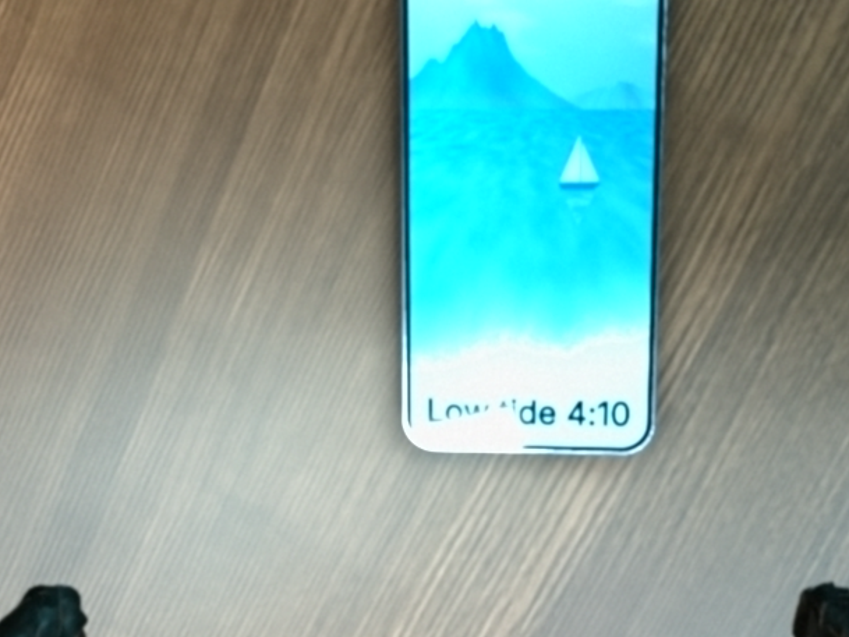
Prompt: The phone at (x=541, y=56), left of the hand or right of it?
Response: Right.

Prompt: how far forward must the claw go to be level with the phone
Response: About 158 mm.

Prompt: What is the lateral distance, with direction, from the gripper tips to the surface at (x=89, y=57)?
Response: Left: 105 mm.

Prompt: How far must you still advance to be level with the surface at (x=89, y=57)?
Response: About 169 mm.

